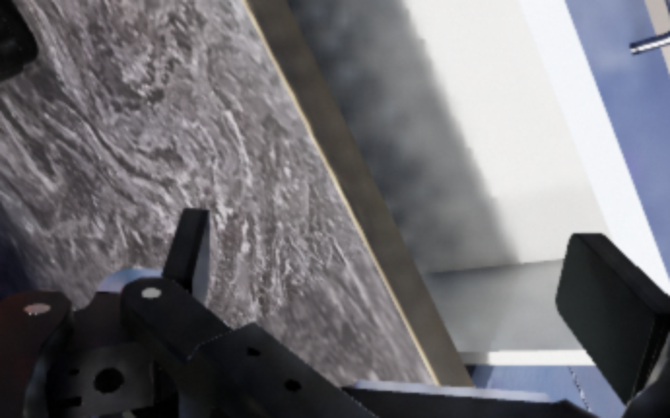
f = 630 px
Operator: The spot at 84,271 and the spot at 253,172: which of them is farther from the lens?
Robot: The more distant is the spot at 84,271.
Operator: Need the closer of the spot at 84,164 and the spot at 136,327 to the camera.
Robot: That's the spot at 136,327.
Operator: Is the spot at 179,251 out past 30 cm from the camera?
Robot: No
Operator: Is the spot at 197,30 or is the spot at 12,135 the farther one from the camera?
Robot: The spot at 12,135, I'd say.
